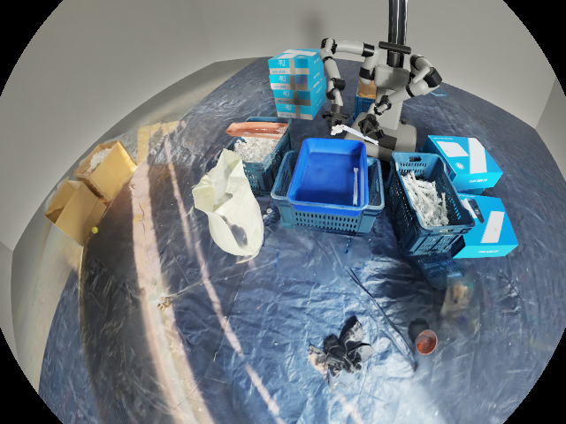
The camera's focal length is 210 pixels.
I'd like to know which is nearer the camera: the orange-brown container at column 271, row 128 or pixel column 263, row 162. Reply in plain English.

The nearer one is pixel column 263, row 162.

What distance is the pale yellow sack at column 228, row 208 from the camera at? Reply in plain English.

Roughly 842 mm.

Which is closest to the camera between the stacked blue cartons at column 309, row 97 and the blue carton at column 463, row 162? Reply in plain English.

The blue carton is closer.

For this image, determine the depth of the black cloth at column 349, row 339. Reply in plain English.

724 mm.

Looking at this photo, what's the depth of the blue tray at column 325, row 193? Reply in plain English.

Approximately 927 mm.

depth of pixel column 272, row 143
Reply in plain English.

I'd say 1260 mm.

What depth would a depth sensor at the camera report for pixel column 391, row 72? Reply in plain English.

Pixel column 391, row 72 sits about 846 mm away.

